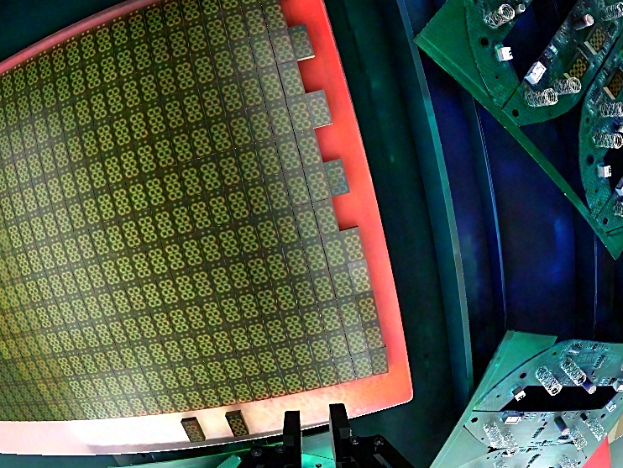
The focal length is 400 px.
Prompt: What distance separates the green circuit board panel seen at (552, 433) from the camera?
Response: 0.240 metres

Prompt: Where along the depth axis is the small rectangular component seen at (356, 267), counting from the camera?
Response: 0.220 metres

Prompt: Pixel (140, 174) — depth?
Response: 0.204 metres

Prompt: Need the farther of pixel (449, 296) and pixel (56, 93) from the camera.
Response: pixel (449, 296)

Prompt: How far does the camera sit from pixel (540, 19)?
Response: 0.210 metres

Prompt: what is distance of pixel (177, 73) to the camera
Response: 0.194 metres

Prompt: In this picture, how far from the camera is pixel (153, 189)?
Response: 0.206 metres

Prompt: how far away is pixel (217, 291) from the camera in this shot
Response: 0.219 metres

